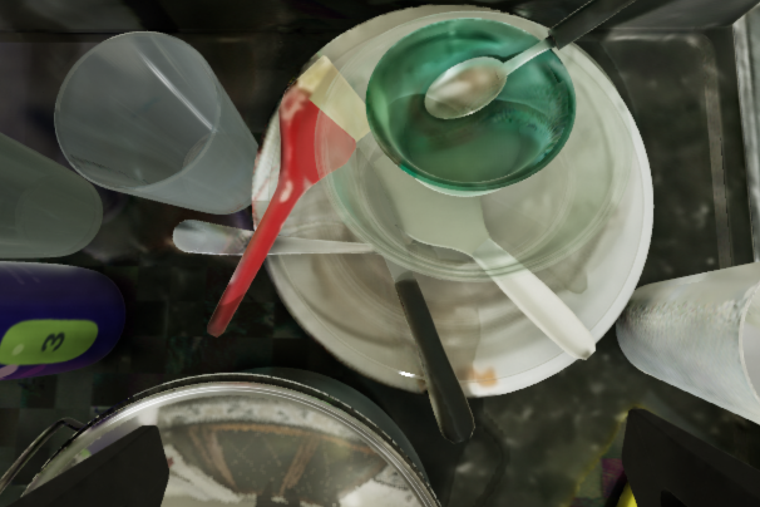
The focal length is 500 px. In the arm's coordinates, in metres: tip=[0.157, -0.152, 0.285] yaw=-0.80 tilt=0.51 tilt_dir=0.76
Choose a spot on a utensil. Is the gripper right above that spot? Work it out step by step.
Utensil: pixel (195, 240)
Going straight down, the gripper lands at: (396, 348)
Error right in the picture: about -0.118 m
Error up in the picture: about 0.069 m
Picture right, in the arm's axes = (cos(yaw), sin(yaw)) = (cos(-0.80), sin(-0.80)) = (0.697, -0.717)
Picture up, in the arm's axes = (-sin(yaw), cos(yaw)) = (0.717, 0.697)
Move = error right * picture right + error up * picture up = -0.118 * (0.697, -0.717) + 0.069 * (0.717, 0.697) = (-0.033, 0.133) m
Goal = tip + move = (0.157, -0.152) + (-0.033, 0.133) = (0.124, -0.019) m
Length of the move = sqrt((-0.033)^2 + 0.133^2) = 0.137 m
Lined up (within 0.02 m)? 0.137 >= 0.02, so no
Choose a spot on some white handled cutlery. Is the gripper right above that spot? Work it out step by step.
White handled cutlery: pixel (548, 306)
Going straight down, the gripper lands at: (396, 348)
Error right in the picture: about 0.091 m
Error up in the picture: about 0.020 m
Picture right, in the arm's axes = (cos(yaw), sin(yaw)) = (cos(-0.80), sin(-0.80)) = (0.697, -0.717)
Picture up, in the arm's axes = (-sin(yaw), cos(yaw)) = (0.717, 0.697)
Move = error right * picture right + error up * picture up = 0.091 * (0.697, -0.717) + 0.020 * (0.717, 0.697) = (0.078, -0.051) m
Goal = tip + move = (0.157, -0.152) + (0.078, -0.051) = (0.235, -0.203) m
Length of the move = sqrt(0.078^2 + (-0.051)^2) = 0.093 m
Lined up (within 0.02 m)? 0.093 >= 0.02, so no
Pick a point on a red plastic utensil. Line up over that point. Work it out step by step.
Red plastic utensil: pixel (299, 168)
Going straight down, the gripper lands at: (396, 348)
Error right in the picture: about -0.055 m
Error up in the picture: about 0.110 m
Picture right, in the arm's axes = (cos(yaw), sin(yaw)) = (cos(-0.80), sin(-0.80)) = (0.697, -0.717)
Picture up, in the arm's axes = (-sin(yaw), cos(yaw)) = (0.717, 0.697)
Move = error right * picture right + error up * picture up = -0.055 * (0.697, -0.717) + 0.110 * (0.717, 0.697) = (0.041, 0.116) m
Goal = tip + move = (0.157, -0.152) + (0.041, 0.116) = (0.198, -0.036) m
Length of the move = sqrt(0.041^2 + 0.116^2) = 0.123 m
Lined up before the move (within 0.02 m)? 0.123 >= 0.02, so no
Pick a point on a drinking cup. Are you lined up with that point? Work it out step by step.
Drinking cup: pixel (177, 134)
Going straight down, the gripper lands at: (396, 348)
Error right in the picture: about -0.150 m
Error up in the picture: about 0.151 m
Picture right, in the arm's axes = (cos(yaw), sin(yaw)) = (cos(-0.80), sin(-0.80)) = (0.697, -0.717)
Picture up, in the arm's axes = (-sin(yaw), cos(yaw)) = (0.717, 0.697)
Move = error right * picture right + error up * picture up = -0.150 * (0.697, -0.717) + 0.151 * (0.717, 0.697) = (0.004, 0.213) m
Goal = tip + move = (0.157, -0.152) + (0.004, 0.213) = (0.161, 0.061) m
Length of the move = sqrt(0.004^2 + 0.213^2) = 0.213 m
Lined up (within 0.02 m)? 0.213 >= 0.02, so no
